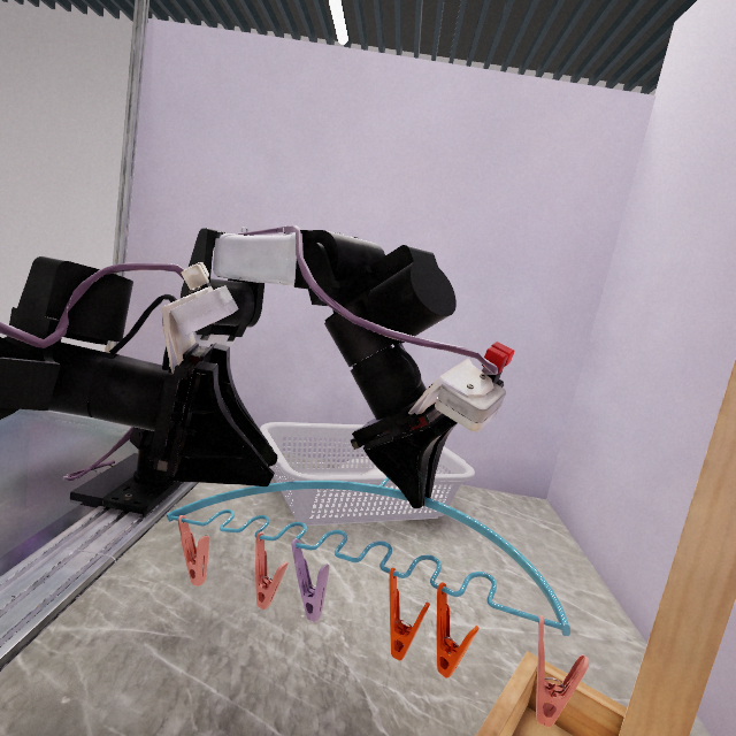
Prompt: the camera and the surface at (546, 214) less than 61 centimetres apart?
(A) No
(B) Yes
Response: A

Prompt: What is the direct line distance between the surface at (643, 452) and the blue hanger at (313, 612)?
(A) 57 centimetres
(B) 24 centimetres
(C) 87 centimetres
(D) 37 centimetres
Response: A

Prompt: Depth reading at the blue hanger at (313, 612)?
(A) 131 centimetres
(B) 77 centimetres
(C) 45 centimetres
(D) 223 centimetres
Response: C

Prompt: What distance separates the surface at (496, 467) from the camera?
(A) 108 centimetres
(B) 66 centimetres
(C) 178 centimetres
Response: A

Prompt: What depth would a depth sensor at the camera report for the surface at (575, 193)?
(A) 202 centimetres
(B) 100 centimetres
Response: B

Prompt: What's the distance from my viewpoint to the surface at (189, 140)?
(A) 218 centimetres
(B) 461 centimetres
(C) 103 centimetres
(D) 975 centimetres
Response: C

